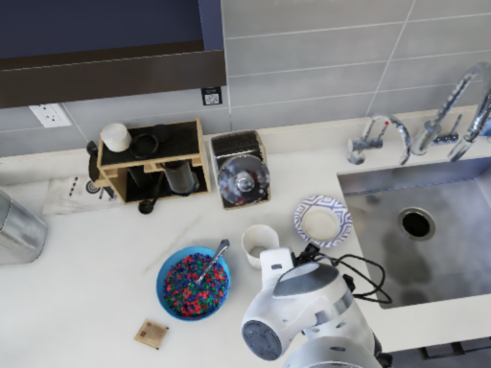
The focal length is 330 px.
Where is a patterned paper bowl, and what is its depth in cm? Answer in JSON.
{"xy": [319, 219], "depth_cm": 92.5}
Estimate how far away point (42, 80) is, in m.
0.330
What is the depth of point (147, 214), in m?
0.926
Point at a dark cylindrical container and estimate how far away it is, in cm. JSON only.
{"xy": [179, 177], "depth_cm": 86.7}
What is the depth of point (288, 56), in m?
0.766
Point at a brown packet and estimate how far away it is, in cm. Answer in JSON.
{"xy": [149, 333], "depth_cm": 77.5}
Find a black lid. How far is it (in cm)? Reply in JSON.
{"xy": [150, 146], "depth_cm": 82.3}
